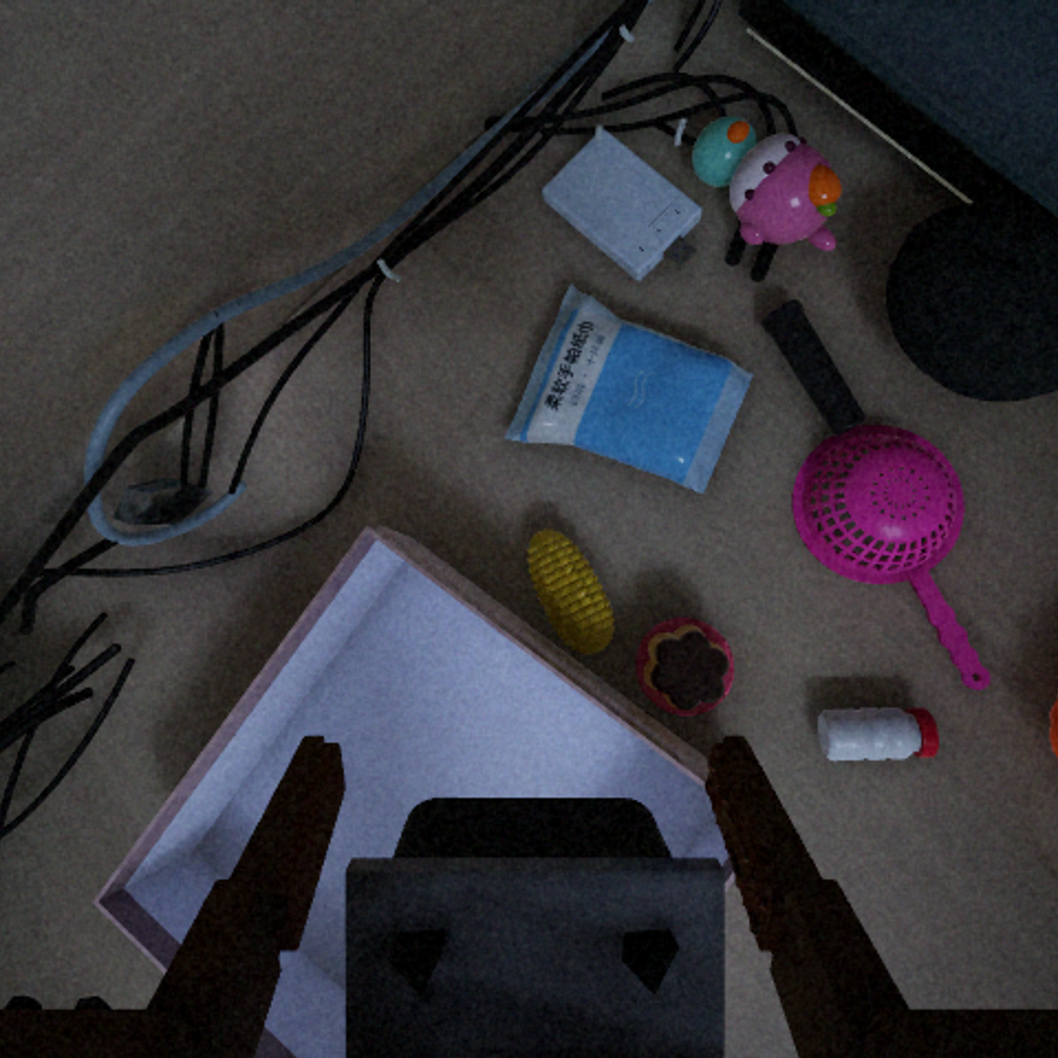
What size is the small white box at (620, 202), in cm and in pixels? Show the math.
Physical size ≈ 8.3 cm
Opposite edges: (571, 160), (689, 261)
Size in pixels = sqrt((689 - 571)^2 + (261 - 160)^2) = 155 px
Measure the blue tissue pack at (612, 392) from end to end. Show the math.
Physical size ≈ 9.8 cm
Opposite edges: (537, 361), (724, 439)
Size in pixels = sqrt((724 - 537)^2 + (439 - 361)^2) = 203 px
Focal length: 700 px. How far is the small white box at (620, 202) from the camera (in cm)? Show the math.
Distance from the camera = focal length * physical size / size in pixels = 700 * 8.3 / 155 = 37.5 cm
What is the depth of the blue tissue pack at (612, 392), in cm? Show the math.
Distance from the camera = focal length * physical size / size in pixels = 700 * 9.8 / 203 = 33.8 cm
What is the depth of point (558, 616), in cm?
32.3
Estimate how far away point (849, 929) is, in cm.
9.6
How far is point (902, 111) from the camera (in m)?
0.325
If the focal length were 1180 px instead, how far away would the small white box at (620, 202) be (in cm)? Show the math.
Distance from the camera = focal length * physical size / size in pixels = 1180 * 8.3 / 155 = 63.2 cm
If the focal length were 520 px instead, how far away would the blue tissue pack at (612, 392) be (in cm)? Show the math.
Distance from the camera = focal length * physical size / size in pixels = 520 * 9.8 / 203 = 25.1 cm
